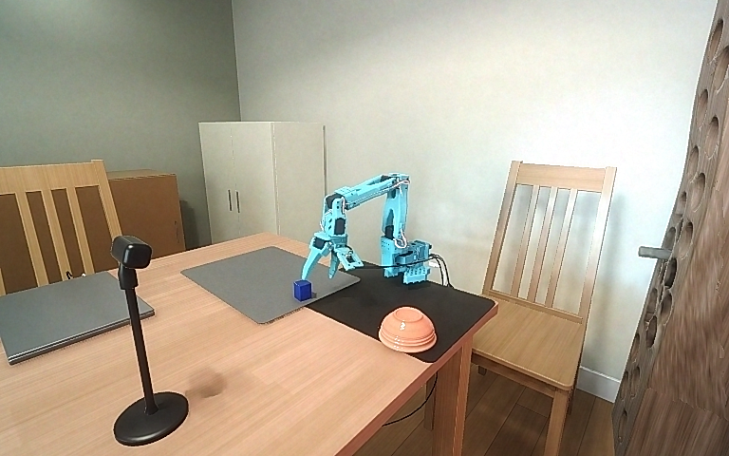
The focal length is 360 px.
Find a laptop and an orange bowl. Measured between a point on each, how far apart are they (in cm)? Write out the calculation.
Laptop: pixel (71, 303), depth ~ 73.1 cm
Orange bowl: pixel (397, 332), depth ~ 61.1 cm
Difference across the image ~ 65.5 cm
Depth difference = 73.1 - 61.1 = 12.0 cm
Distance = sqrt(difference across the image**2 + depth difference**2) = sqrt(65.5**2 + 12.0**2) = 66.6 cm
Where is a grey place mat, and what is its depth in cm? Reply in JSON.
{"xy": [263, 269], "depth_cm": 95.1}
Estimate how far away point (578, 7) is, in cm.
134.3
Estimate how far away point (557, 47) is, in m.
1.41
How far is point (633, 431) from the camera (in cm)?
112.9
